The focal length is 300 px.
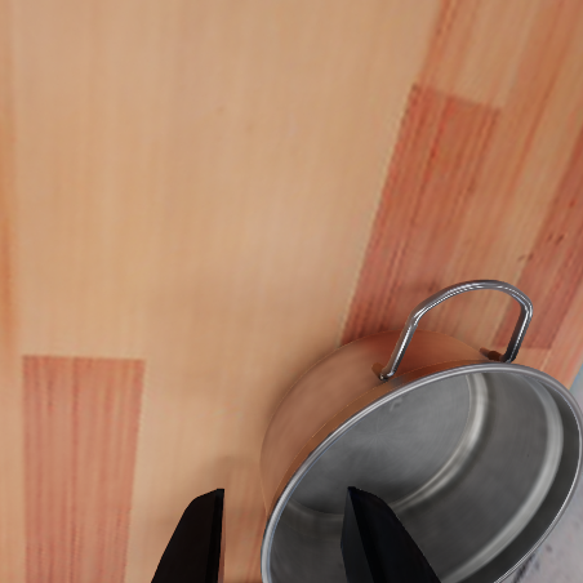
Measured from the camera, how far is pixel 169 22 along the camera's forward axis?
57 mm

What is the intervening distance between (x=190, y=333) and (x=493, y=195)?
10.2cm

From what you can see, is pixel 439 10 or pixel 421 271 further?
pixel 421 271

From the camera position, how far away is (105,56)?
5.6 cm

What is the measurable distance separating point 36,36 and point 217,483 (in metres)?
0.134

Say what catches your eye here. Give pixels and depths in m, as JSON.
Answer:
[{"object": "silver metal container", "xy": [492, 446], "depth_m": 0.131}]

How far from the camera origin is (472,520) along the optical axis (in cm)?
12.9

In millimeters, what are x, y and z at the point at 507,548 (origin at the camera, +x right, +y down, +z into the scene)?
(71, 85, 122)

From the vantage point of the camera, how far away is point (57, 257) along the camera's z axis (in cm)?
6.7

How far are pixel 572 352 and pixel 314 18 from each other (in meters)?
0.157

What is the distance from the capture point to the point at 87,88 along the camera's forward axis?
5.7cm

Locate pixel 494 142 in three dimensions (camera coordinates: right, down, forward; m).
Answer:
(0.059, -0.045, 0.093)

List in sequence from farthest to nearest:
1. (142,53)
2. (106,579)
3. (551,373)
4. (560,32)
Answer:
(551,373)
(106,579)
(560,32)
(142,53)

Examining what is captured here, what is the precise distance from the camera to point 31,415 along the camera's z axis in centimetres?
8.0

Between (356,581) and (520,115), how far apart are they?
0.440 ft

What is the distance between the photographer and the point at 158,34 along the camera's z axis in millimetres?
57

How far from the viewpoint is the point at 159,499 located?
0.105m

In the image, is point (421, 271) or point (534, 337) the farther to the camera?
point (534, 337)
